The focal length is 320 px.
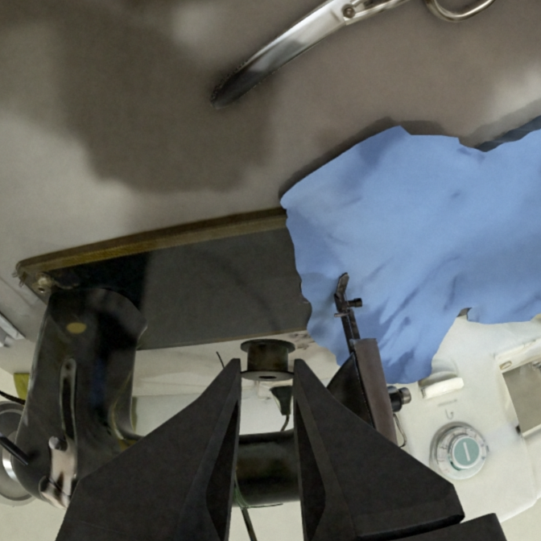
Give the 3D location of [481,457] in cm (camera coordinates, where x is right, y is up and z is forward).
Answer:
(24.0, -21.7, 26.9)

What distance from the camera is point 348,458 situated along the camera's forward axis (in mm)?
51

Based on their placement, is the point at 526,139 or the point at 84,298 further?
the point at 84,298

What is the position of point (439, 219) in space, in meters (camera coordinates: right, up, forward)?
(0.129, 0.038, 0.219)

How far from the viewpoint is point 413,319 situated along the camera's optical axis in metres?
0.33

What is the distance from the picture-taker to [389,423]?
194 mm

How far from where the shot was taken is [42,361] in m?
0.22

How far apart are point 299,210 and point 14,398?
0.34m

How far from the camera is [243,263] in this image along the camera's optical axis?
0.25m

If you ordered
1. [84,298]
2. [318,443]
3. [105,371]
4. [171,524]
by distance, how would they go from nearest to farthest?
1. [171,524]
2. [318,443]
3. [105,371]
4. [84,298]

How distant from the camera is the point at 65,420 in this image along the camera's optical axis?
7.28 inches

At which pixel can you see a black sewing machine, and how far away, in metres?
(109, 314), 0.260 metres

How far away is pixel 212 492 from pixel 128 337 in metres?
0.24

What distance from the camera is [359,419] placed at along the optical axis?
6.6 cm

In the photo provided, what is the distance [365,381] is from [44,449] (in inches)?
9.57

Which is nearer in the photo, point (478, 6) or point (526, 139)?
point (478, 6)

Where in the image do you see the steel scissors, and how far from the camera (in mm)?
(307,35), 124 mm

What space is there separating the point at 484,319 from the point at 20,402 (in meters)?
0.57

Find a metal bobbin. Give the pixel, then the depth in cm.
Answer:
(262, 369), 10.3 cm

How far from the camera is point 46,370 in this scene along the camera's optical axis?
21.2cm
